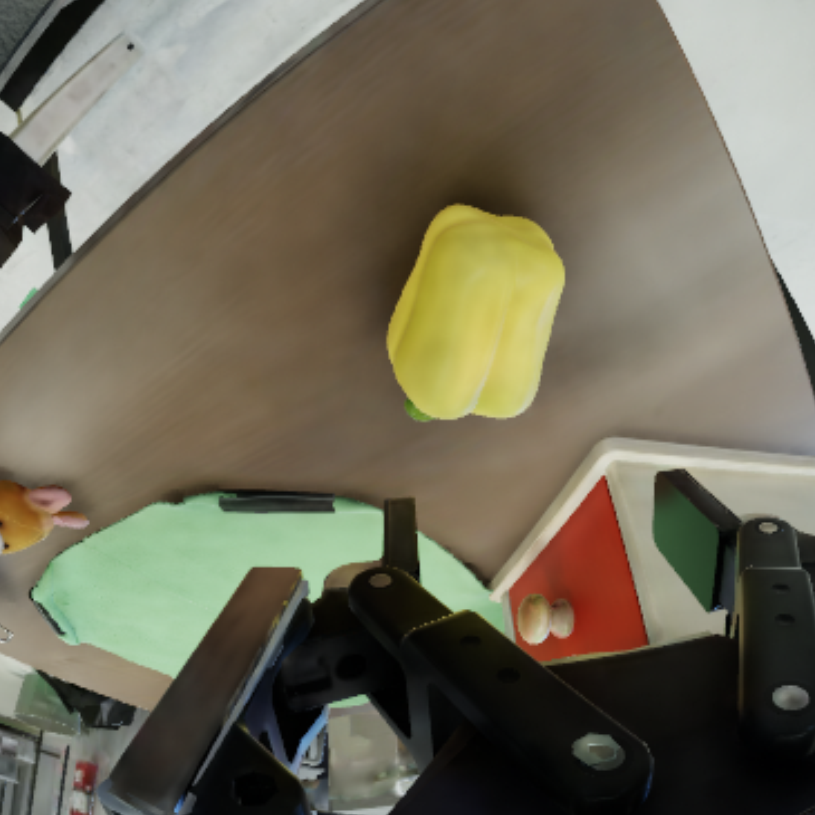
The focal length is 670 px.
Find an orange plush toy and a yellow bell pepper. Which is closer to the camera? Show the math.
Orange plush toy: at (21, 519), depth ≈ 26.9 cm
Yellow bell pepper: at (447, 347), depth ≈ 18.0 cm
Comparison: 18.0 < 26.9
Closer: yellow bell pepper
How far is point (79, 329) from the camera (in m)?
0.218
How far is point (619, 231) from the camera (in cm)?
20.5
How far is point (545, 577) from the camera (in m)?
0.312
